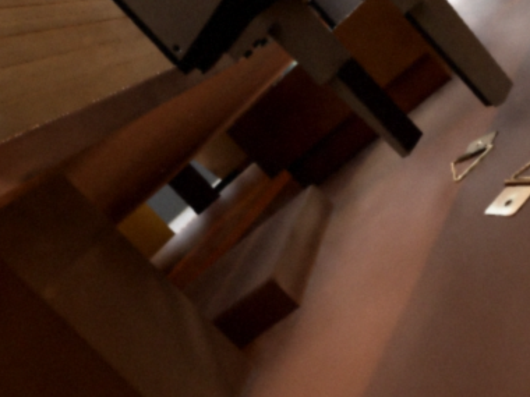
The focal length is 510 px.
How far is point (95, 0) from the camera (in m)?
0.43
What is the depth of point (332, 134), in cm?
37.3
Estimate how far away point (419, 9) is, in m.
0.17
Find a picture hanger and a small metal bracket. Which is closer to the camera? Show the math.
Picture hanger: at (520, 188), depth ~ 15.0 cm
Small metal bracket: at (476, 151), depth ~ 19.7 cm
Compare the depths: 15.0 < 19.7
Closer: picture hanger
